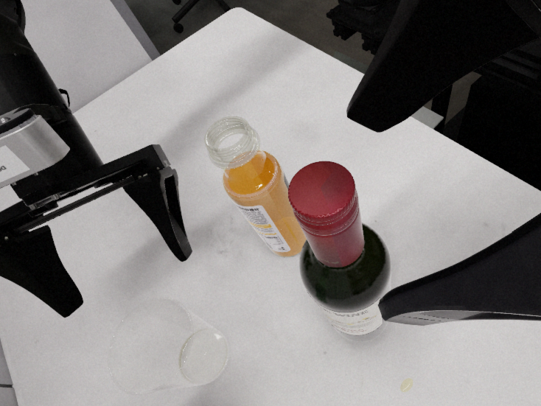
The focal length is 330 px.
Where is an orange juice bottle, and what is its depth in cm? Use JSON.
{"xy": [277, 222], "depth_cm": 31.7}
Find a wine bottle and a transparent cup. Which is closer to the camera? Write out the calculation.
Wine bottle: at (343, 264), depth ~ 18.2 cm
Transparent cup: at (151, 346), depth ~ 31.6 cm
Comparison: 18.2 < 31.6
Closer: wine bottle
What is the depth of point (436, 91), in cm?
14.0
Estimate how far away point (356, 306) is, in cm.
20.4
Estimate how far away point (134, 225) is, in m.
0.457
